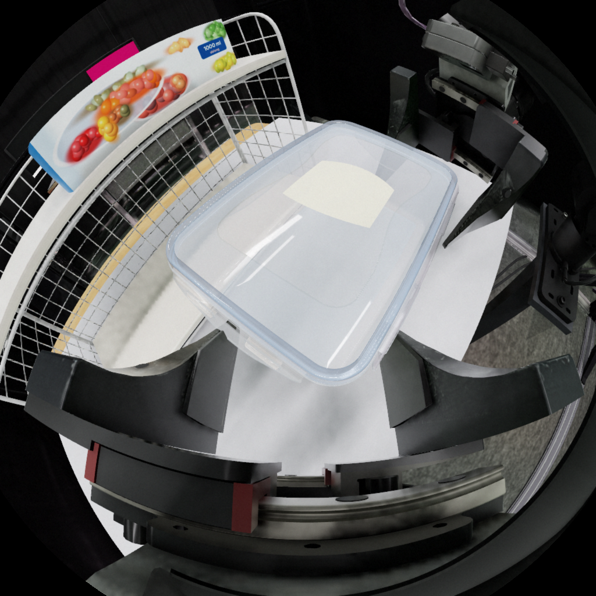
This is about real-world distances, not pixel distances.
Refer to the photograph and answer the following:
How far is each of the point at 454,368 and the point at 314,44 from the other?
5.268 ft

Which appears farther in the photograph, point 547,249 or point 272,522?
point 547,249

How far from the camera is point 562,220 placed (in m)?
0.203

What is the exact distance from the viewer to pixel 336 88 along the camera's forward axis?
997 mm

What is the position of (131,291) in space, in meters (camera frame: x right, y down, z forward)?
(-0.242, -0.009, 0.299)

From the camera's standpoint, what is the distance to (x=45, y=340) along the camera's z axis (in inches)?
37.05

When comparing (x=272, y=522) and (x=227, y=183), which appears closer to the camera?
(x=272, y=522)

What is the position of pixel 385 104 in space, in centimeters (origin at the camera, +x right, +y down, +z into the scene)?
(44.9, -99.2, 91.8)

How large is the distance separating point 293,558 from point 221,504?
0.012 m

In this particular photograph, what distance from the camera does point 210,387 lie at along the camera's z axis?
0.337 ft

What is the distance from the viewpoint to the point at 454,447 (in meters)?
0.064

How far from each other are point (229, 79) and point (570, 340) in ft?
4.513

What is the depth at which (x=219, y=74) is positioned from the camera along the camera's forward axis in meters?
0.133

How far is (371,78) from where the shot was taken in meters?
0.835

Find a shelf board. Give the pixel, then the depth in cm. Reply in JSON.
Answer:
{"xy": [50, 230], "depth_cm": 9.2}

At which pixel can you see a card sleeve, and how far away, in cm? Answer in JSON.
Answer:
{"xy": [107, 115], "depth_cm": 8.9}

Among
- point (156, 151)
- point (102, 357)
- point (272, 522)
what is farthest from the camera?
point (156, 151)

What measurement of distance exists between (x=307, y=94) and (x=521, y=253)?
4.971ft

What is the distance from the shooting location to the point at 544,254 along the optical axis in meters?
0.202
